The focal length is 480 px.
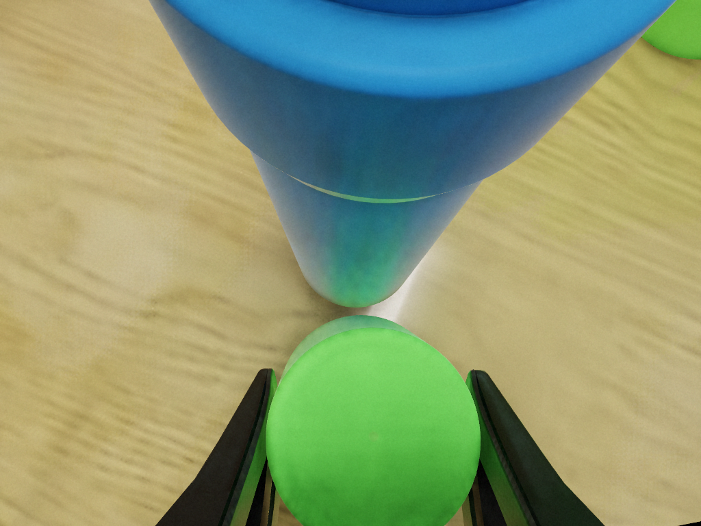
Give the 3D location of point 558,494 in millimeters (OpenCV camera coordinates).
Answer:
(35, 39, 81)

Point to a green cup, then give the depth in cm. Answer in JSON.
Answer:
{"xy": [396, 457], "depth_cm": 9.4}

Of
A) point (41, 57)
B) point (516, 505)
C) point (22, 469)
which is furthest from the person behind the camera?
point (41, 57)

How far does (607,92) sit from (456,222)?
8.8 cm

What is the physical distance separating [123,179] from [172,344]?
69 mm

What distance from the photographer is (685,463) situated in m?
0.177

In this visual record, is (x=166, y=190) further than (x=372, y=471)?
Yes

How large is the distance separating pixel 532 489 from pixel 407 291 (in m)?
0.108

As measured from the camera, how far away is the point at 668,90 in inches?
8.07

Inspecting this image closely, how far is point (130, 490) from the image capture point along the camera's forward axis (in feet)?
0.560

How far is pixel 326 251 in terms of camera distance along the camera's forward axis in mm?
99

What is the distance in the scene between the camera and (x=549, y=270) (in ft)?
0.621

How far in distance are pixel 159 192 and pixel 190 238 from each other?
0.91 inches

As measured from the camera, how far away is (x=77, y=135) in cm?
19.5

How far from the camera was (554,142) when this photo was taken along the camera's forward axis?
0.199 metres

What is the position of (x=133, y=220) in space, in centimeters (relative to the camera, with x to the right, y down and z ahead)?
(-8.6, -1.7, 18.9)

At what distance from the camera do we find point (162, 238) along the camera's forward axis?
0.617 feet

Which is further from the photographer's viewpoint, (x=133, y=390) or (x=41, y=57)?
(x=41, y=57)
